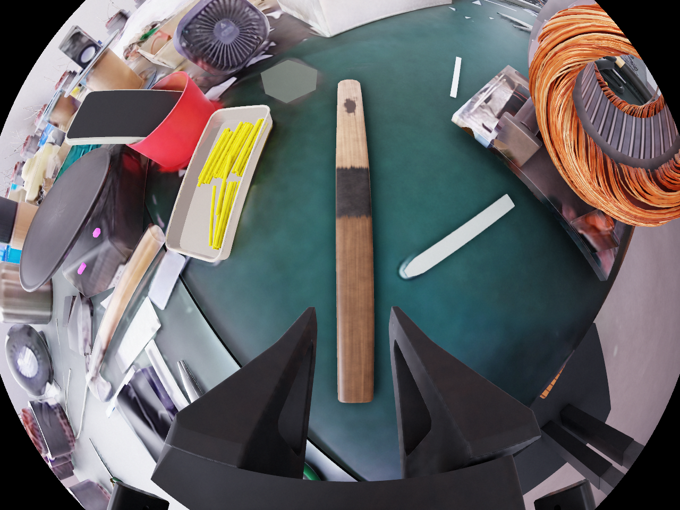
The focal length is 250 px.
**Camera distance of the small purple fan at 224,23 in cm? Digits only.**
18.3

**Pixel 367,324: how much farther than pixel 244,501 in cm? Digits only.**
14.3

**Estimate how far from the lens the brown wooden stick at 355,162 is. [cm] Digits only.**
18.5

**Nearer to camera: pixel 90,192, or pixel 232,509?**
pixel 232,509

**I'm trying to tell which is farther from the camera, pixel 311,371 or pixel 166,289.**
pixel 166,289

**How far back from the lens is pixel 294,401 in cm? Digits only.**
8.4

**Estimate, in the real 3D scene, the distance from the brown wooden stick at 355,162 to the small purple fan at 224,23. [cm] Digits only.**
25.8

